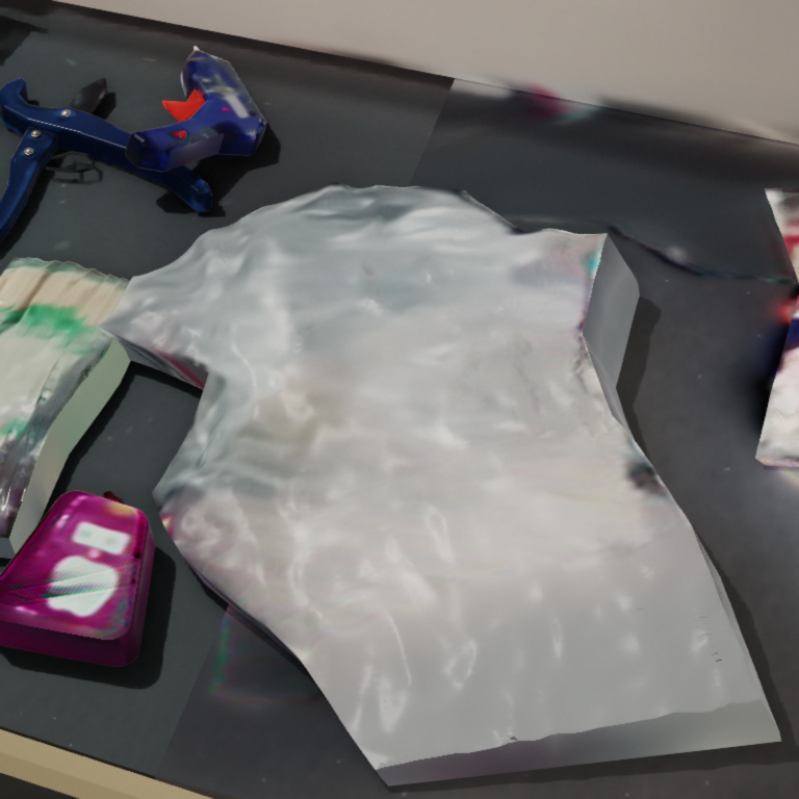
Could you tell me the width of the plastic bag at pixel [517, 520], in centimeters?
27 centimetres

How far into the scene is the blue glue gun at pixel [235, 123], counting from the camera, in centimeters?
145 centimetres or so.

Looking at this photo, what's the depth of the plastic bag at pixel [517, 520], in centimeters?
It's 117 centimetres away.

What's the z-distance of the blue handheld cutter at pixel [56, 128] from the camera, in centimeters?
Roughly 146 centimetres from the viewpoint.

